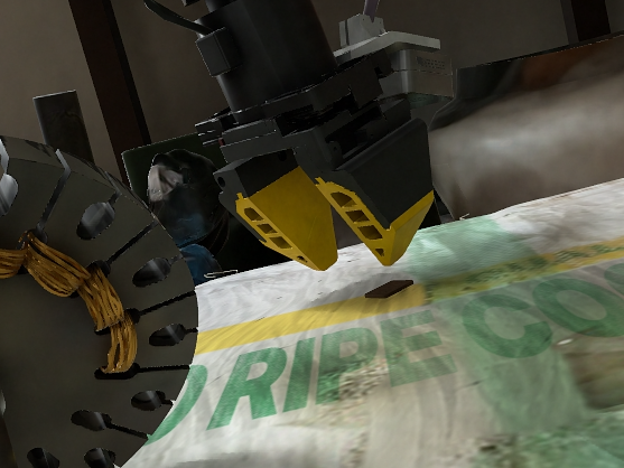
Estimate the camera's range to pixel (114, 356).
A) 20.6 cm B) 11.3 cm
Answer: A
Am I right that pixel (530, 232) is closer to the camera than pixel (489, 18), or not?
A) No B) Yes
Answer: B
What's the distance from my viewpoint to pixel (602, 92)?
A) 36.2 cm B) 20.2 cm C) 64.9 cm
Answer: C
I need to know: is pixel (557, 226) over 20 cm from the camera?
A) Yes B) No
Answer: A
